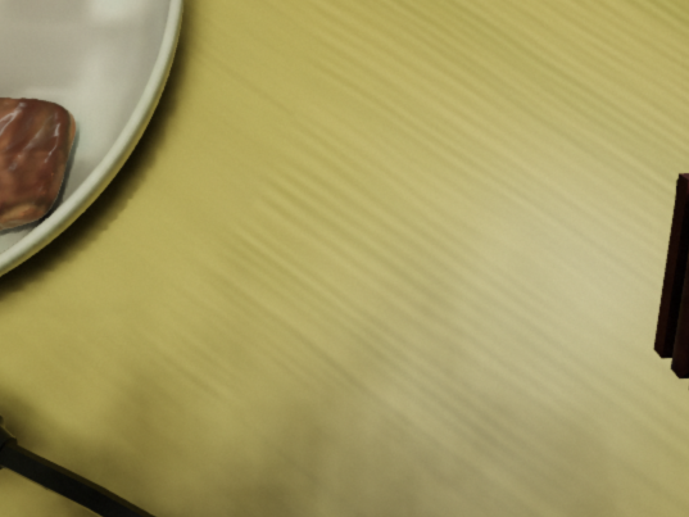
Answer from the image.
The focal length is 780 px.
Compute the depth of the spot at (94, 145) in camera coordinates. I need it in inches. Number only.
Answer:
9.7
Estimate the distance from the camera to the spot at (185, 298). I need it in inches. Number only.
Answer:
9.4
From the camera's point of view, is the spot at (380, 345) more than 14 inches away?
Answer:
No
Distance from camera: which is greater, the spot at (448, 484) or the spot at (397, 9)?
Answer:
spot at (397, 9)
Taking depth into account, what's the distance between the spot at (489, 434) and the spot at (28, 114) in inches? Number only.
Answer:
6.6
The spot at (28, 114) — depth in inches? Number only.
Answer:
9.3
